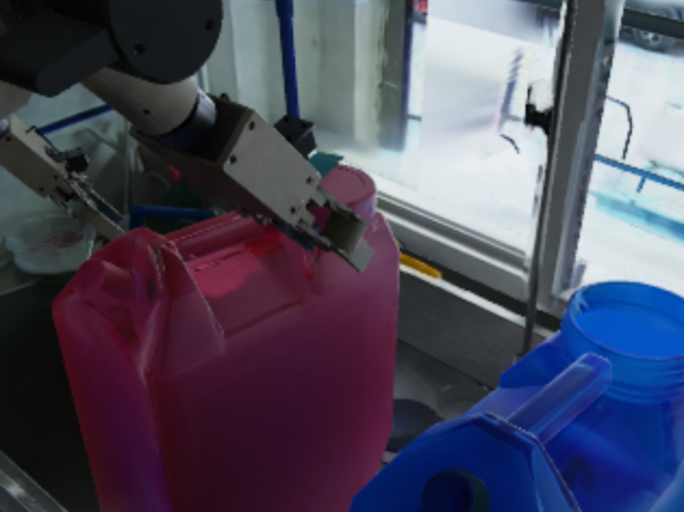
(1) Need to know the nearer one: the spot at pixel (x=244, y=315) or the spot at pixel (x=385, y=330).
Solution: Looks like the spot at pixel (x=244, y=315).
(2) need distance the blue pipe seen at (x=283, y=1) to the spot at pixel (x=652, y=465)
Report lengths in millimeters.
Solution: Roughly 824 millimetres in a straight line.
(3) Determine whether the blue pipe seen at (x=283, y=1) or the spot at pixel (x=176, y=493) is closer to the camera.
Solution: The spot at pixel (x=176, y=493) sits closer.
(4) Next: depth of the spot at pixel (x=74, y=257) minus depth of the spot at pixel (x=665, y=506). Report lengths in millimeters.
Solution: I'd say 926 millimetres.
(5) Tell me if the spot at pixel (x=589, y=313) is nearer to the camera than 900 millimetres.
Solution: yes
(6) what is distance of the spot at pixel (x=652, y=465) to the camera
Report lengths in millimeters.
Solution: The depth is 532 millimetres.
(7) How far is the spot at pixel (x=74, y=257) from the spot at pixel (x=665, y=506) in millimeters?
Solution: They're about 1180 millimetres apart.
